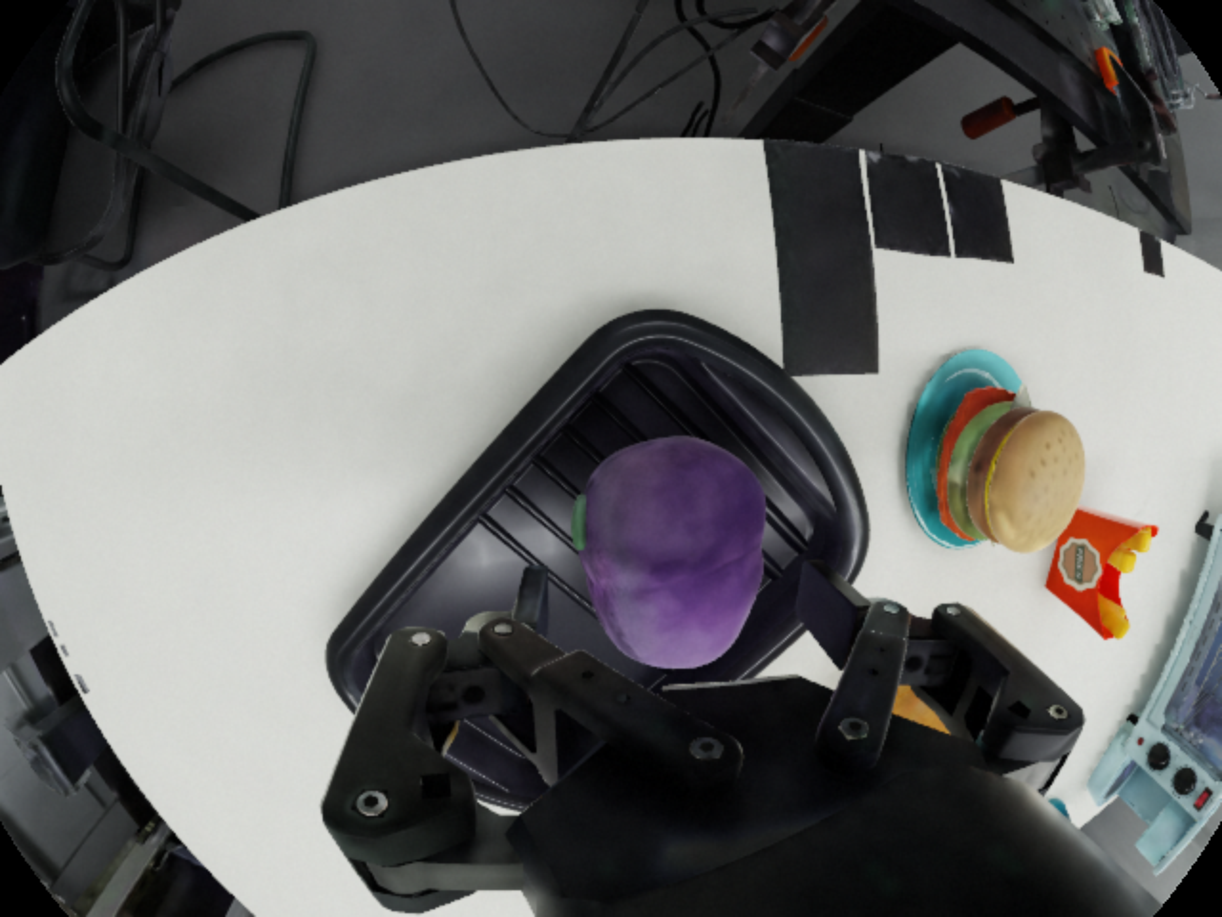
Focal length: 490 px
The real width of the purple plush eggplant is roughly 63 mm.
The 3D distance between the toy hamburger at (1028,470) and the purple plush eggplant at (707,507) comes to 138 mm.
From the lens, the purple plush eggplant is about 148 mm away.
